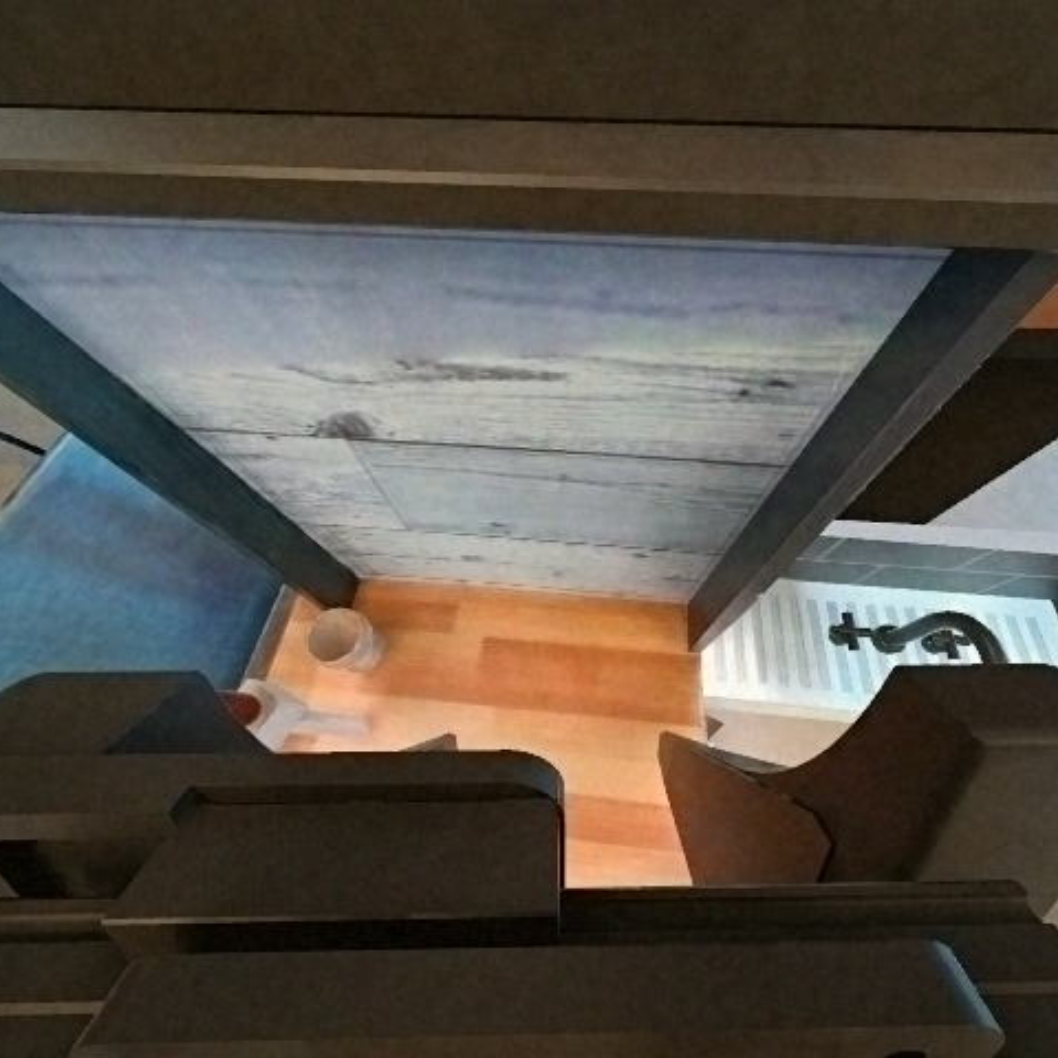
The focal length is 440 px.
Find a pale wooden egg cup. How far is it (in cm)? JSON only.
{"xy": [327, 649], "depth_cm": 37.7}
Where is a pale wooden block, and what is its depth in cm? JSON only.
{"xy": [281, 699], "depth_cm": 25.4}
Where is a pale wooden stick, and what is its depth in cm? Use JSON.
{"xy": [353, 728], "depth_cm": 35.3}
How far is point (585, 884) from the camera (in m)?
0.329
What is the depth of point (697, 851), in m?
0.112
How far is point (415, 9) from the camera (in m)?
0.091
